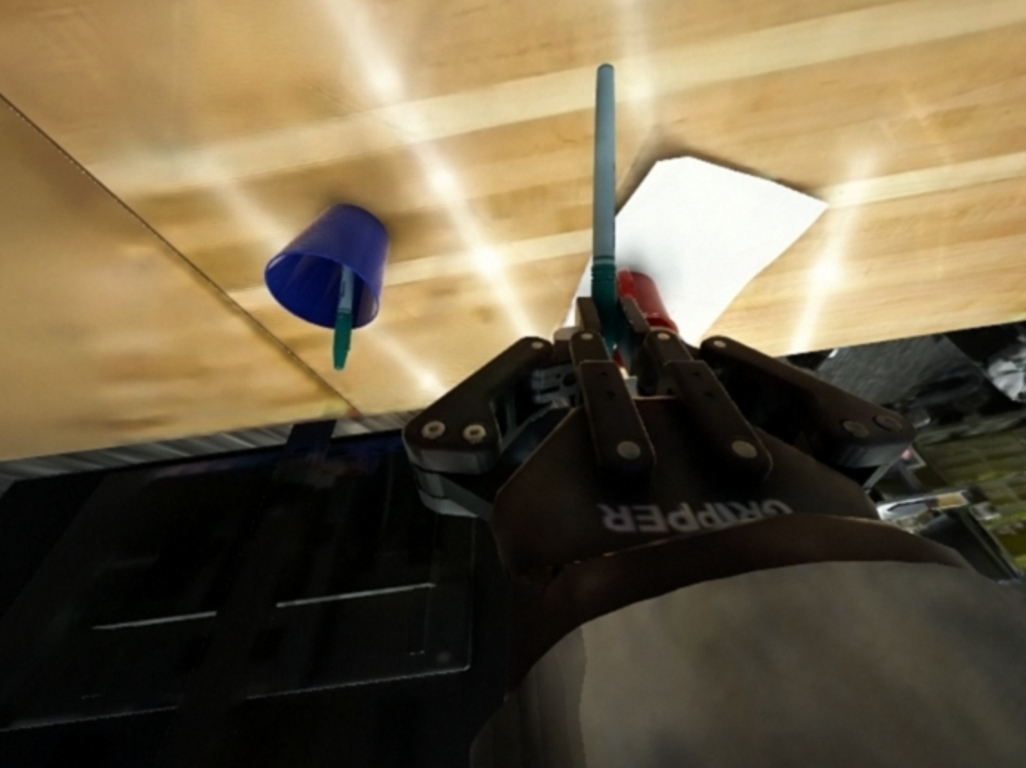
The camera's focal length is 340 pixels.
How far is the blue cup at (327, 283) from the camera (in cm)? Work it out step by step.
Physical size ≈ 11.4 cm
Endpoints: (296, 315), (384, 227)
Apparent size = √((384 - 296)² + (315 - 227)²) = 124 px
Depth = focal length × physical size / apparent size = 340 × 11.4 / 124 = 31.3 cm
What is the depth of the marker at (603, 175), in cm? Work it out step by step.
Physical size ≈ 8.9 cm
Endpoints: (603, 63), (603, 264)
Apparent size = 264 - 63 = 201 px
Depth = focal length × physical size / apparent size = 340 × 8.9 / 201 = 15.1 cm
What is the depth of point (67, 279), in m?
0.358
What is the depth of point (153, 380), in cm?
48.7
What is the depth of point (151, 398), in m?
0.517
